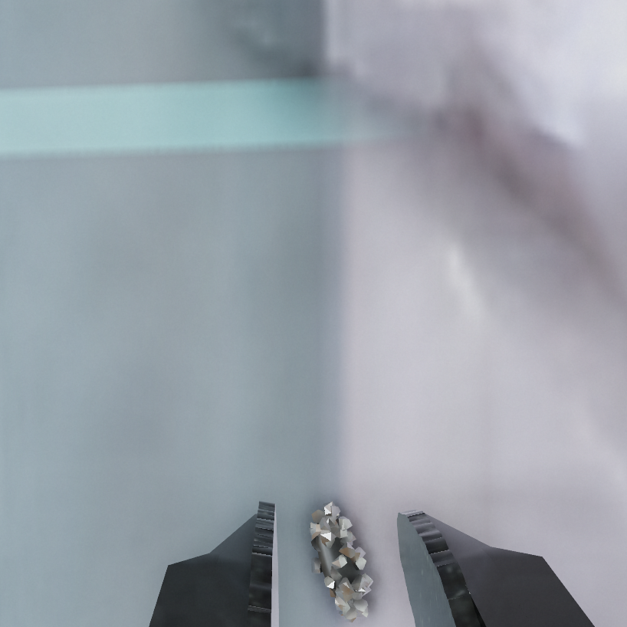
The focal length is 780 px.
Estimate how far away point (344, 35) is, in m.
0.170
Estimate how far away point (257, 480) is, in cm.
16.8
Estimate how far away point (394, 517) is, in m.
0.166
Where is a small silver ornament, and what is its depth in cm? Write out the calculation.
Pixel: (342, 551)
Endpoints: (314, 512), (364, 616)
Apparent span = sqrt((364 - 314)^2 + (616 - 512)^2) = 115 px
Real span ≈ 2.4 cm
Distance = focal length * real span / apparent span = 780 * 2.4 / 115 = 16.3 cm
